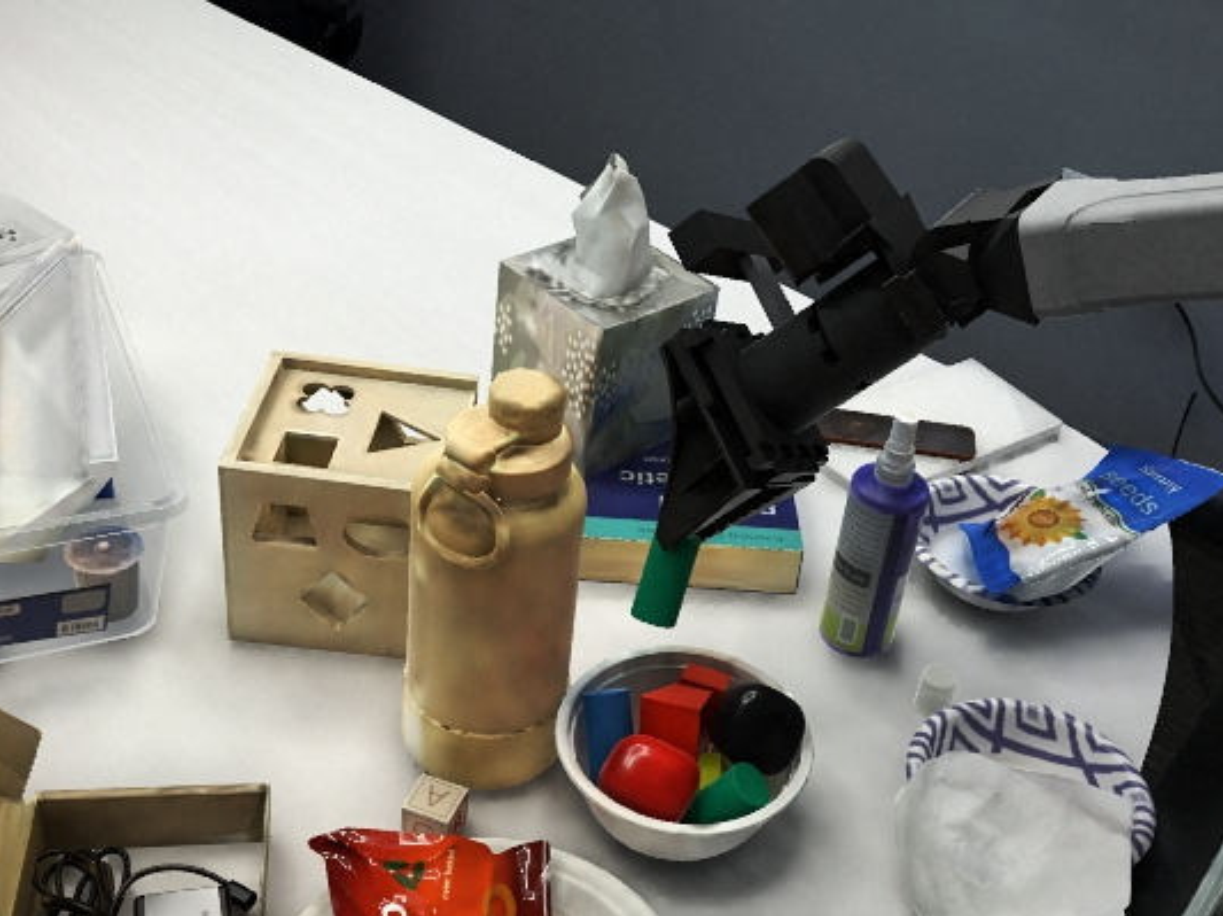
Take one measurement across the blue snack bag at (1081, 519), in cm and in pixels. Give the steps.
Actual size: about 17.8 cm
Endpoints: (979, 575), (1188, 462)
Size in the image = sqrt((1188 - 979)^2 + (575 - 462)^2) = 238 px
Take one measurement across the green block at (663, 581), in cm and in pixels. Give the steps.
Actual size: about 4.8 cm
Endpoints: (651, 623), (674, 546)
Size in the image = sqrt((674 - 651)^2 + (623 - 546)^2) = 80 px
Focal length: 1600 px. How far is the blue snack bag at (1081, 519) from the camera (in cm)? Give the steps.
Distance = focal length * actual size / size in the image = 1600 * 17.8 / 238 = 119.7 cm
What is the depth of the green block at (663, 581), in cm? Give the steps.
Distance = focal length * actual size / size in the image = 1600 * 4.8 / 80 = 96.0 cm
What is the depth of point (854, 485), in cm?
104.2
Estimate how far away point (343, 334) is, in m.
1.362
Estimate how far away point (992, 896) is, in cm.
92.2
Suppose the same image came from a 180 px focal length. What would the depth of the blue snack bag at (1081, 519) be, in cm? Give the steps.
Distance = focal length * actual size / size in the image = 180 * 17.8 / 238 = 13.5 cm
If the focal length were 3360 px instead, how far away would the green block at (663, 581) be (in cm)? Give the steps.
Distance = focal length * actual size / size in the image = 3360 * 4.8 / 80 = 201.6 cm
